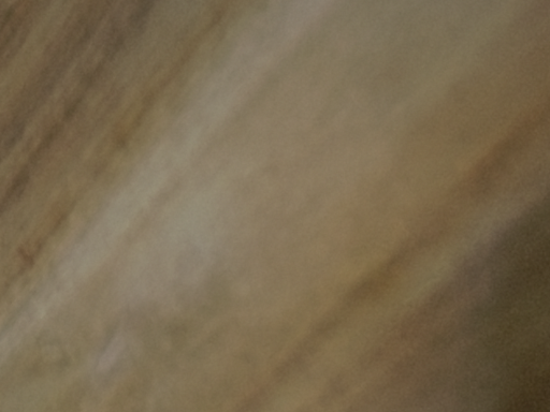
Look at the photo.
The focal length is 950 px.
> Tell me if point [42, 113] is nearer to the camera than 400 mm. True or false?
True.
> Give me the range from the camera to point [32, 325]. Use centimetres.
Roughly 19.2 cm.
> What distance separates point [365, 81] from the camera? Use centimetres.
Roughly 14.2 cm.
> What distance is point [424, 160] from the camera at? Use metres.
Roughly 0.137 m.
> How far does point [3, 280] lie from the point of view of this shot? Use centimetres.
Roughly 19.6 cm.
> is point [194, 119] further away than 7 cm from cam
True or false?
True.
